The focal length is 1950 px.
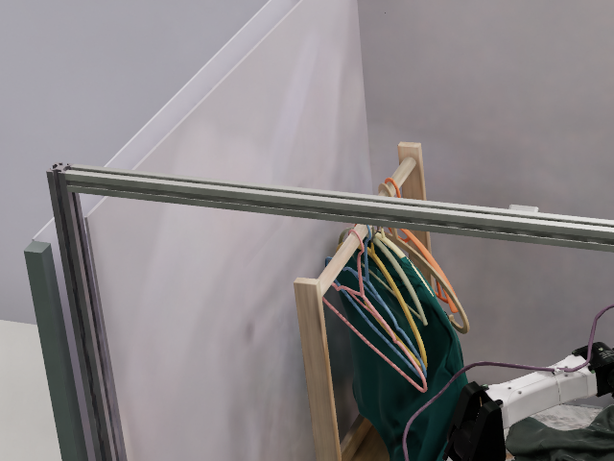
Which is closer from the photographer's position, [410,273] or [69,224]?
[69,224]

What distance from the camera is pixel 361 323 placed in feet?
11.754

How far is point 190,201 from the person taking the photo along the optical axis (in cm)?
264.4

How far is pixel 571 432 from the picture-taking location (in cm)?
371.5

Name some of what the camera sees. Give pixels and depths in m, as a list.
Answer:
- blue clothes hanger (369, 236): 3.405 m
- pink clothes hanger (362, 293): 3.437 m
- yellow clothes hanger (380, 263): 3.450 m
- beige clothes hanger (394, 235): 3.543 m
- pale green clothes hanger (404, 279): 3.377 m
- wooden clothes rack (322, 415): 3.309 m

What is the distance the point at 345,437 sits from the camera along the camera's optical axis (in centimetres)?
376.1

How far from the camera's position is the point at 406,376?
3.394 m

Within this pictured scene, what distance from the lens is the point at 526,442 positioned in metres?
3.746

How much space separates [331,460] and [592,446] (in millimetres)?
594

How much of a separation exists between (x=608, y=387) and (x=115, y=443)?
32.32 inches

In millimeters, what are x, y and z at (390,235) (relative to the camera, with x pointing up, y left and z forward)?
(-10, -153, 3561)

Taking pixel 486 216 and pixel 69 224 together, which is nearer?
pixel 486 216

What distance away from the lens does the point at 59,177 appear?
8.887ft

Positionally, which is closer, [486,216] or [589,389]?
[486,216]

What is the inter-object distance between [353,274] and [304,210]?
953mm

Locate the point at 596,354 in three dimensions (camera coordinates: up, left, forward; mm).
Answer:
(-203, -473, 3191)

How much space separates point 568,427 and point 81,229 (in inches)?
54.65

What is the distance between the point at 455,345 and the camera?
3.406 metres
